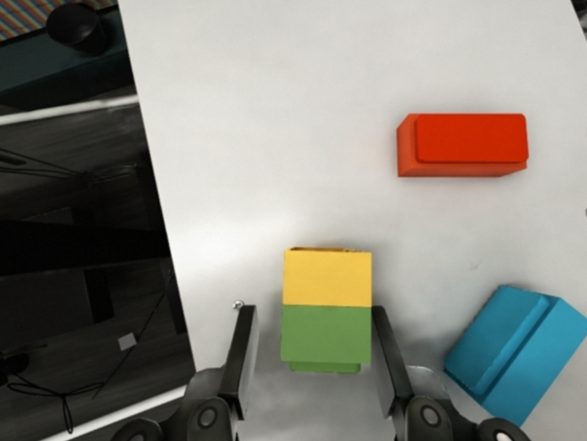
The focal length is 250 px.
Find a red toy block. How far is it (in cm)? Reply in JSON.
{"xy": [476, 150], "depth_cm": 13.4}
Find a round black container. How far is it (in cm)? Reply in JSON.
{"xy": [86, 30], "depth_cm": 85.5}
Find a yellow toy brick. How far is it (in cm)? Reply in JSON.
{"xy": [343, 284], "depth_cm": 8.9}
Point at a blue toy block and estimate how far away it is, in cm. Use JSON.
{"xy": [533, 355], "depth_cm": 11.7}
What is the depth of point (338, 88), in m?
0.164
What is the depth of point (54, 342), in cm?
96.5
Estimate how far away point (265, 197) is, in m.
0.158
